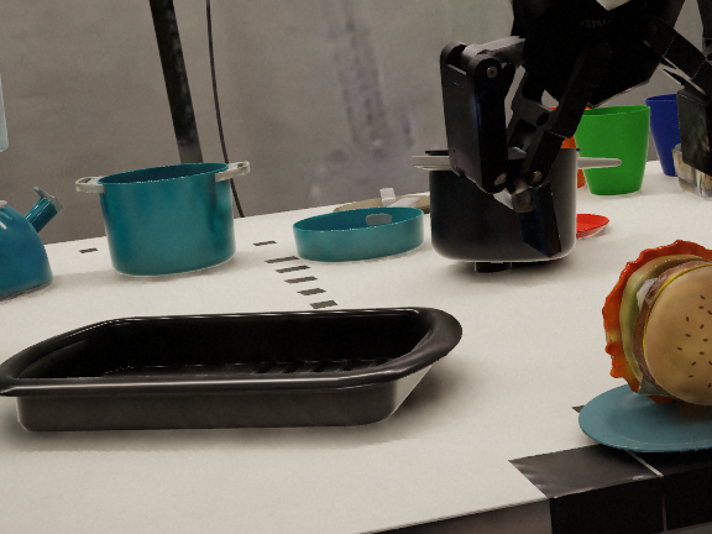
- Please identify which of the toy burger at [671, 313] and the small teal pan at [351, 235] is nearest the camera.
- the toy burger
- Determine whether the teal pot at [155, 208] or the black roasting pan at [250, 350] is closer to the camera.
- the black roasting pan
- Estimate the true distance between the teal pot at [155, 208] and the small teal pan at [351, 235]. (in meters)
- 0.16 m
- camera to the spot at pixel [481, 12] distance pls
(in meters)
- 1.75 m
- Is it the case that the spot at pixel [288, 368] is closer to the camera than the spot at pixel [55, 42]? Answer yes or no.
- yes
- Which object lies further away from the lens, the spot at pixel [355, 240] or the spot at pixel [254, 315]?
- the spot at pixel [355, 240]
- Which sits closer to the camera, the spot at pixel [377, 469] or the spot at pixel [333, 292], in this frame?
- the spot at pixel [377, 469]
